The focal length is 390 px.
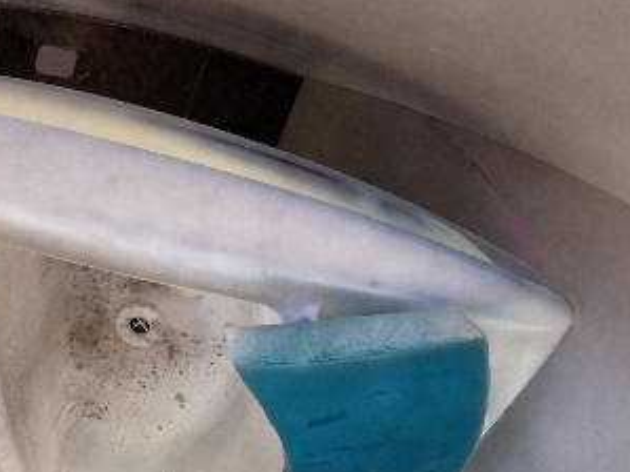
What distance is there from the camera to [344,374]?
103mm

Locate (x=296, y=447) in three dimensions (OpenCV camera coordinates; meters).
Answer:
(-0.007, 0.068, 0.114)

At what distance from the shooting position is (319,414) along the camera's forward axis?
0.11 meters

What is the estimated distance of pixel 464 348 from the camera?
0.347 feet

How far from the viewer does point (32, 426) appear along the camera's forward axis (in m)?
0.27

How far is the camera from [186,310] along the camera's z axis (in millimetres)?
396

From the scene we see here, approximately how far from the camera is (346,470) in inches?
4.84

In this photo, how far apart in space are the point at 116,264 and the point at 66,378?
38.2 centimetres

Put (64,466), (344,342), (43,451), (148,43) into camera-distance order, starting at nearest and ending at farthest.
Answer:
1. (344,342)
2. (43,451)
3. (64,466)
4. (148,43)

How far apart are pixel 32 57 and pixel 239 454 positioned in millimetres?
1005

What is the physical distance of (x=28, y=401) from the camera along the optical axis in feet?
0.86

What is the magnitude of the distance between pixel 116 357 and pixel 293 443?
374 millimetres

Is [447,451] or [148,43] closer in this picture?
[447,451]

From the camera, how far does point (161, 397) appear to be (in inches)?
17.20

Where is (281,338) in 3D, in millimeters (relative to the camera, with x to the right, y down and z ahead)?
(-10, 29, 110)

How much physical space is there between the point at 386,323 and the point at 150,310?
34.5 centimetres

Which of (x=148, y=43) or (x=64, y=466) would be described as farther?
(x=148, y=43)
